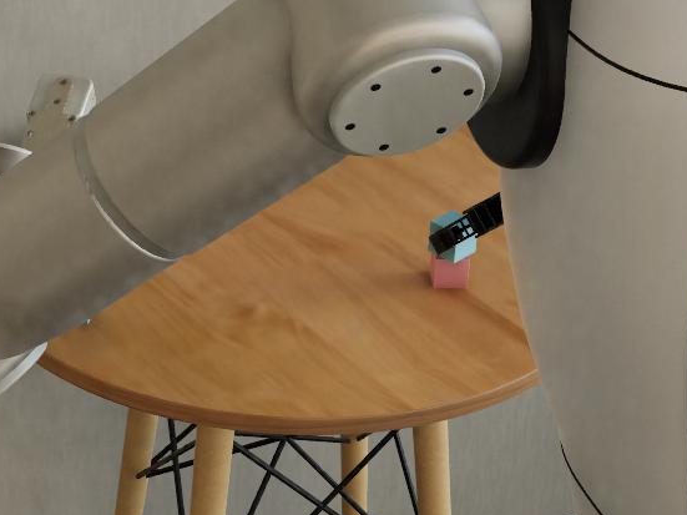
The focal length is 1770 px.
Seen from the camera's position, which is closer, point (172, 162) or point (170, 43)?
point (172, 162)

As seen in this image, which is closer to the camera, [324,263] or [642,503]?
[642,503]

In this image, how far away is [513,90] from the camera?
80.1 cm

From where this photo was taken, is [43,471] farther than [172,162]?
Yes

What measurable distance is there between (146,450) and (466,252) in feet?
1.575

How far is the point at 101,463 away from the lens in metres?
2.073

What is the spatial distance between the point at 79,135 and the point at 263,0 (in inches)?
4.51

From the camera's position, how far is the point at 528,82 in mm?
791

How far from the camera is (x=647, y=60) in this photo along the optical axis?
73.7cm

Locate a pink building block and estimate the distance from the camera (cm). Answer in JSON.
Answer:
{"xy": [453, 273], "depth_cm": 155.0}

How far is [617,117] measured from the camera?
2.467 ft

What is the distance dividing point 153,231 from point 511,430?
1.543 metres

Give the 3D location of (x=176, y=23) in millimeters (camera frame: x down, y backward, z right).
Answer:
(-241, -1823, -172)

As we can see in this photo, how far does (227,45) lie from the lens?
2.577 feet

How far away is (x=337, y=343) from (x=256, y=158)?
69.2cm

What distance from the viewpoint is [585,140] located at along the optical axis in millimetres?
774

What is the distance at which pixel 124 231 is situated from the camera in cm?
82.2

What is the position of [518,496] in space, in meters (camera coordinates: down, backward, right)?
(0.321, -2.380, 0.234)
